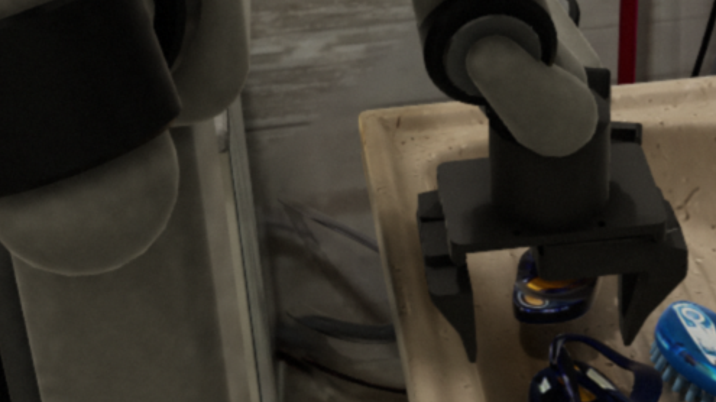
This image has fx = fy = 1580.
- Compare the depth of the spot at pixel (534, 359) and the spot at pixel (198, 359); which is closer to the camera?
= spot at pixel (198, 359)
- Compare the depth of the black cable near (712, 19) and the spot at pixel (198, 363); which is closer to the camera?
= spot at pixel (198, 363)
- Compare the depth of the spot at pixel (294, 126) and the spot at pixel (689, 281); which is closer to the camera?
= spot at pixel (689, 281)
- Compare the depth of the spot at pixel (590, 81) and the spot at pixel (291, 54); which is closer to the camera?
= spot at pixel (590, 81)
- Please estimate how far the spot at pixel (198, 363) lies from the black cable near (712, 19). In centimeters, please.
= 114.4
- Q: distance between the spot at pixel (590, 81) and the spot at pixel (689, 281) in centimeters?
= 21.3
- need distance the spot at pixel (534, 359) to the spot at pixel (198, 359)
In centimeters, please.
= 40.0
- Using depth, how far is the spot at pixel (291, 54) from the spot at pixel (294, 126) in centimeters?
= 10.2
